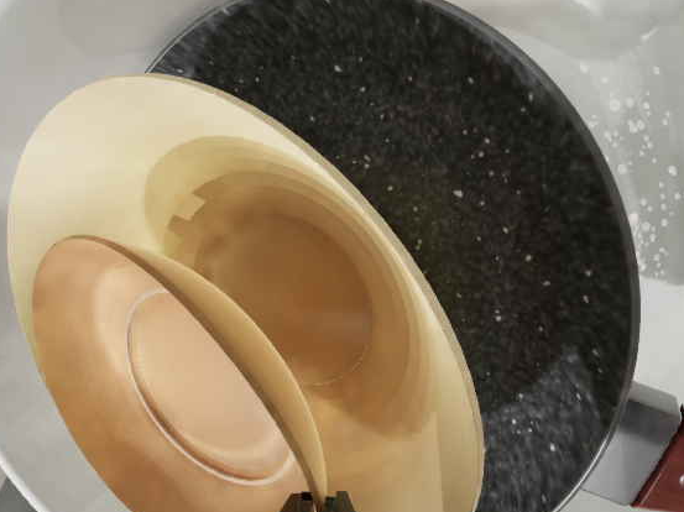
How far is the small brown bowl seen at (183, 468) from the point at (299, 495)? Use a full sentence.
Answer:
The segment joining the small brown bowl seen at (183, 468) and the point at (299, 495) has a length of 0.086 m.
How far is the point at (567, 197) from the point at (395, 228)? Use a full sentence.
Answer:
The segment joining the point at (567, 197) and the point at (395, 228) has a length of 0.068 m.
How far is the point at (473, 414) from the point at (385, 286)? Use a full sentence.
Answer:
The segment joining the point at (473, 414) and the point at (385, 286) has a length of 0.077 m.
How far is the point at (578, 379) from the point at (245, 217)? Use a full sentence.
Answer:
The segment joining the point at (578, 379) and the point at (245, 217) has a length of 0.134 m.
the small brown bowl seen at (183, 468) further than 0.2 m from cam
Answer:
No.
